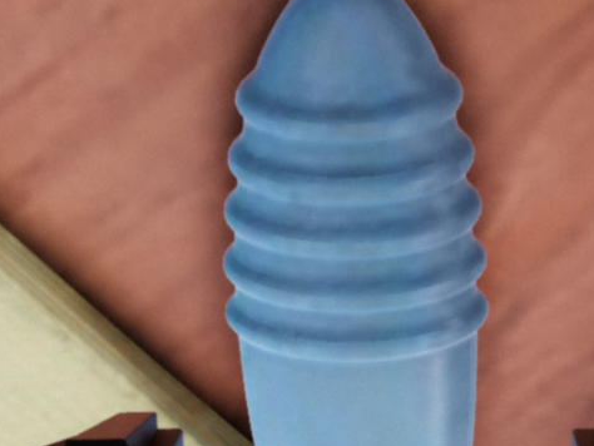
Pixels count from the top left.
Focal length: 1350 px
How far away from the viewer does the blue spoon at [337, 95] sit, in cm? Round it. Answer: I'd estimate 11 cm.
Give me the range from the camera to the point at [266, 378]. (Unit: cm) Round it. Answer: Roughly 13 cm from the viewpoint.
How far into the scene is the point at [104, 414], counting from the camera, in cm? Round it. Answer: Depth: 14 cm.
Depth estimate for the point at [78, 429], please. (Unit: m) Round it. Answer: Depth: 0.14 m.
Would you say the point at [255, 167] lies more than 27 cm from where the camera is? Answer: nope
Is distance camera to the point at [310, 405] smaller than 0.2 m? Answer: yep
